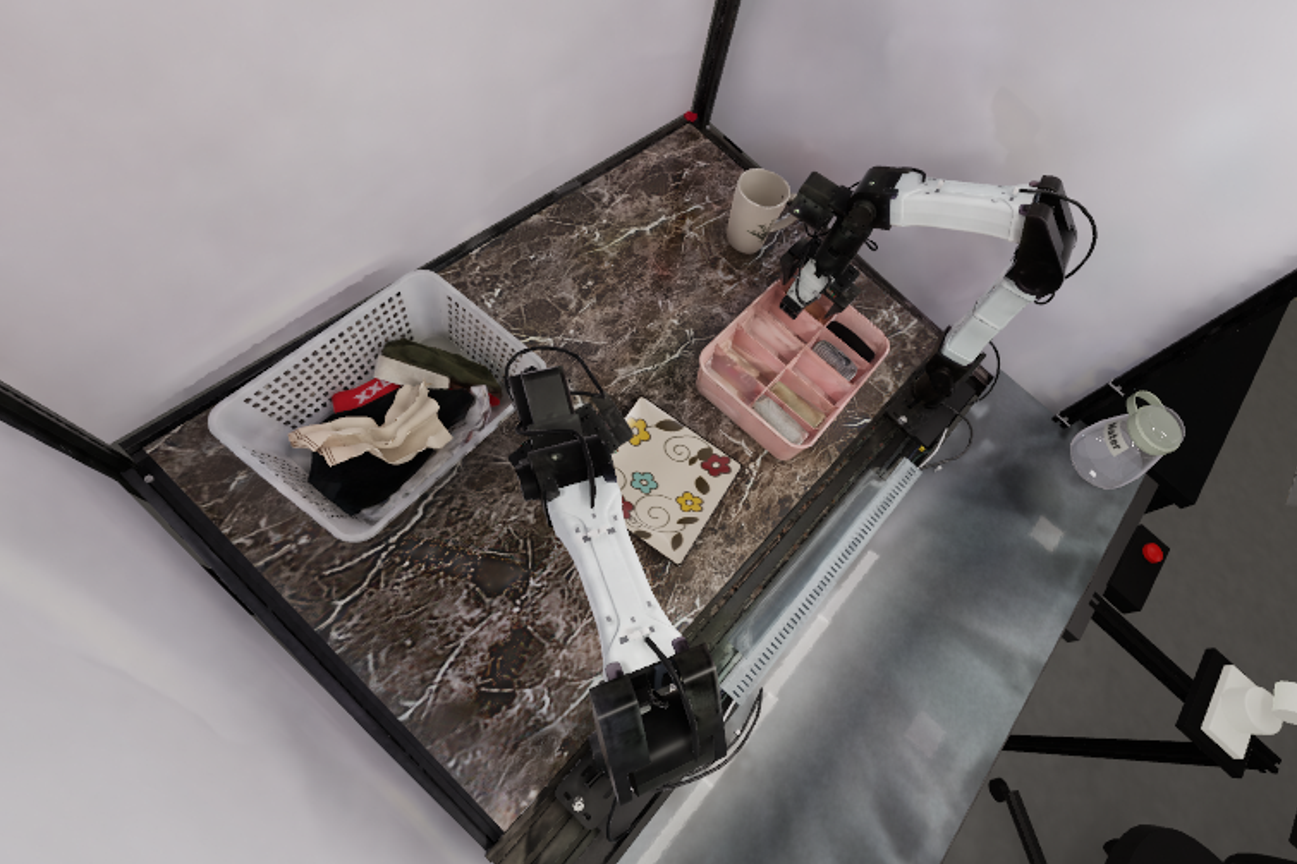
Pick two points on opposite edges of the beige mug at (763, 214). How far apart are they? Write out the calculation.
True size ≈ 14.3 cm
Edges: (756, 250), (772, 171)
Apparent size = sqrt((772 - 756)^2 + (250 - 171)^2) = 81 px
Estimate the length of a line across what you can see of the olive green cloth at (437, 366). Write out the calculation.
True size ≈ 16.5 cm
Edges: (378, 358), (492, 374)
Apparent size = sqrt((492 - 378)^2 + (374 - 358)^2) = 115 px
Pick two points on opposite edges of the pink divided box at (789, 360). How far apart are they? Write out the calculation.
True size ≈ 24.1 cm
Edges: (737, 316), (843, 406)
Apparent size = sqrt((843 - 737)^2 + (406 - 316)^2) = 139 px
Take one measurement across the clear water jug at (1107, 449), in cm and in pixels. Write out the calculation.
True size ≈ 12.5 cm
Edges: (1088, 426), (1133, 480)
Apparent size = sqrt((1133 - 1088)^2 + (480 - 426)^2) = 70 px
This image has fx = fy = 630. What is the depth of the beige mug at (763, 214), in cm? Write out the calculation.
Distance from the camera = focal length * true size / apparent size = 630 * 14.3 / 81 = 111.2 cm
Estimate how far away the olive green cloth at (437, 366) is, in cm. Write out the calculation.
Distance from the camera = focal length * true size / apparent size = 630 * 16.5 / 115 = 90.4 cm
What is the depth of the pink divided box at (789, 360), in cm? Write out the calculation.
Distance from the camera = focal length * true size / apparent size = 630 * 24.1 / 139 = 109.2 cm
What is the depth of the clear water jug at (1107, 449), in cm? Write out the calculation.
Distance from the camera = focal length * true size / apparent size = 630 * 12.5 / 70 = 112.5 cm
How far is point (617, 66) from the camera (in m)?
1.091
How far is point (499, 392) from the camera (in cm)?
96.2
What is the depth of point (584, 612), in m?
0.904
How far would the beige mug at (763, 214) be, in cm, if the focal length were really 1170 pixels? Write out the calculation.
Distance from the camera = focal length * true size / apparent size = 1170 * 14.3 / 81 = 206.6 cm
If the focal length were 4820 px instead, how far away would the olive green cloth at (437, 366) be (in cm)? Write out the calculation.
Distance from the camera = focal length * true size / apparent size = 4820 * 16.5 / 115 = 691.6 cm
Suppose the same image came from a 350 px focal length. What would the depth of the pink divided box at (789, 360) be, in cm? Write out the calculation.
Distance from the camera = focal length * true size / apparent size = 350 * 24.1 / 139 = 60.7 cm
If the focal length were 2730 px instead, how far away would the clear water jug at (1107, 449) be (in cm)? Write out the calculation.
Distance from the camera = focal length * true size / apparent size = 2730 * 12.5 / 70 = 487.5 cm
